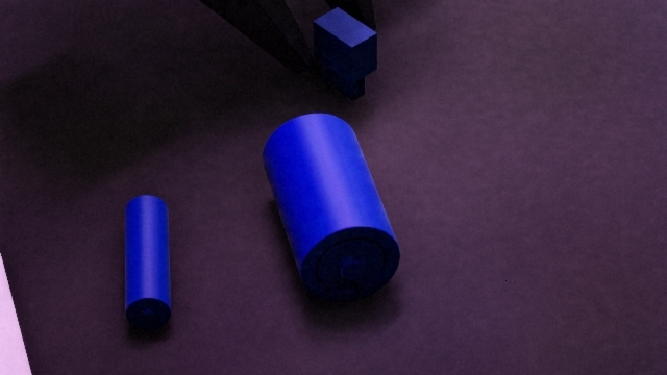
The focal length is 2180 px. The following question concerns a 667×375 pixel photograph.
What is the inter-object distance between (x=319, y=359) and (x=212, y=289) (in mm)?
48

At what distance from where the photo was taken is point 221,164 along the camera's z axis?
0.759 metres

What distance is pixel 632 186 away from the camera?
74.6 centimetres

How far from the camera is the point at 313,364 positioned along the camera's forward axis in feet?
2.252

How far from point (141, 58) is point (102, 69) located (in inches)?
0.59

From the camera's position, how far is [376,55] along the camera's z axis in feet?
2.543

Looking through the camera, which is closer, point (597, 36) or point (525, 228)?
point (525, 228)

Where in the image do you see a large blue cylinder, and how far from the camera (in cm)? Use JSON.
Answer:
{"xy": [318, 226], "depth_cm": 69.0}

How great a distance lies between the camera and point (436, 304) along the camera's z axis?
2.314 feet

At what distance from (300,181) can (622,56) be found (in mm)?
156

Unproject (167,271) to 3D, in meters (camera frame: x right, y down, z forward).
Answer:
(-0.054, 0.027, 0.704)

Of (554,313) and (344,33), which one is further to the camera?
(344,33)

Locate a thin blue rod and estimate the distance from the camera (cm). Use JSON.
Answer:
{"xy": [143, 218], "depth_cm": 71.7}

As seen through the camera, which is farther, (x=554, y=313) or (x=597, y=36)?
(x=597, y=36)

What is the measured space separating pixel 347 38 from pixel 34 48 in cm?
12.3

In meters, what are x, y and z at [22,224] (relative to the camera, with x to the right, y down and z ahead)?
(-0.105, 0.013, 0.737)

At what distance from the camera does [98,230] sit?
0.734 metres

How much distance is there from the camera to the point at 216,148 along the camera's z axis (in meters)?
0.765

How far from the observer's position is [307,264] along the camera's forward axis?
691 mm
